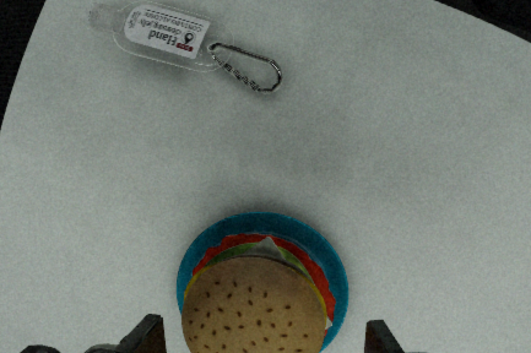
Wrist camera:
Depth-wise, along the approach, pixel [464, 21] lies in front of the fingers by 0.064 meters.
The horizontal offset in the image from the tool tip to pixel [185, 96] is 0.051 meters left.
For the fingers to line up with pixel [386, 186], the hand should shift 0.069 meters right.
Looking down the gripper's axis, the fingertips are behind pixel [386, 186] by 0.062 meters.
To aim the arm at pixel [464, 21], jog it 0.128 meters right and 0.166 meters up.
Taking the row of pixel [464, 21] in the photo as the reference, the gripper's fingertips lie below it.
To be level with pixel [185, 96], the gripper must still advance 0.066 meters.
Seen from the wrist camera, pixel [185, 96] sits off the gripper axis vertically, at 0.113 meters up.
